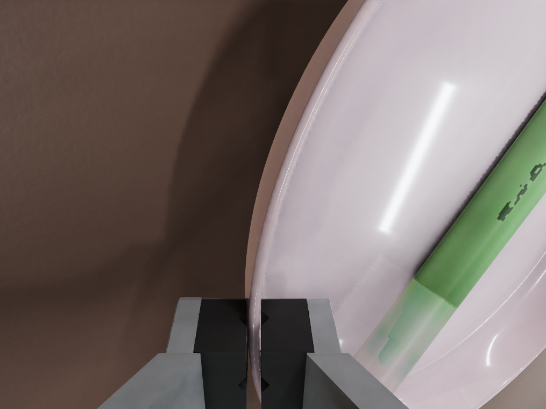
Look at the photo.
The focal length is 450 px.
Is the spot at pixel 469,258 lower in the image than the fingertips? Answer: No.
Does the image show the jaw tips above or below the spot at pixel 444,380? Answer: In the image, the jaw tips are above the spot at pixel 444,380.
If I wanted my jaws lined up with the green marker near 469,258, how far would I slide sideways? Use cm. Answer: Approximately 6 centimetres right.
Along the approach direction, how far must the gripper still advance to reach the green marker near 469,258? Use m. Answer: Close to 0.03 metres.
